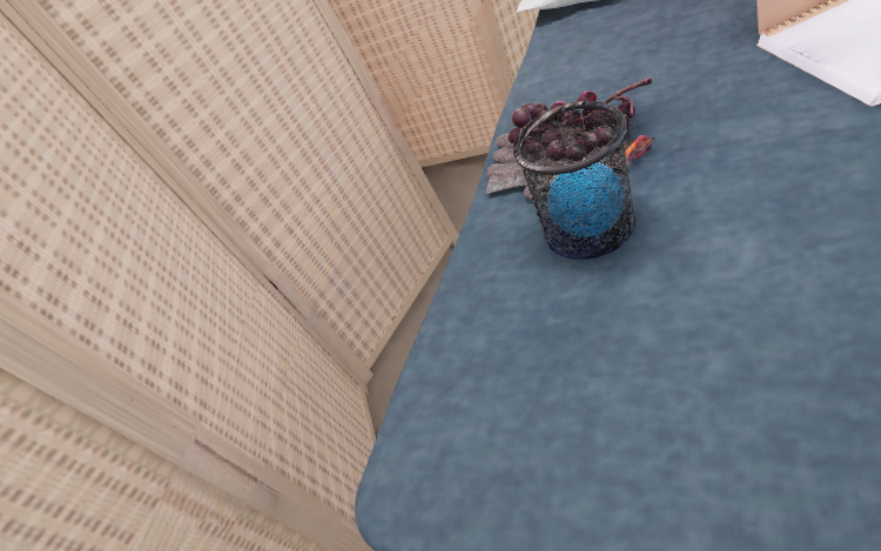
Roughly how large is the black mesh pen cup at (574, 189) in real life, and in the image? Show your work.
Actual size ≈ 12.9 cm
Edge pixels: (566, 103), (582, 258)
Size in the image = √((582 − 566)² + (258 − 103)²) = 156 px
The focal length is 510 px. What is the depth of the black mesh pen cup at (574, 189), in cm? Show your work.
Distance from the camera = focal length × actual size / size in the image = 510 × 12.9 / 156 = 42.2 cm
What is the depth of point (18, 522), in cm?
48.0
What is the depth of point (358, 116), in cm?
123.6
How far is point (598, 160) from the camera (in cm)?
36.7
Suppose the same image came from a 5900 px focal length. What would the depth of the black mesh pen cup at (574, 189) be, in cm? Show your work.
Distance from the camera = focal length × actual size / size in the image = 5900 × 12.9 / 156 = 487.9 cm
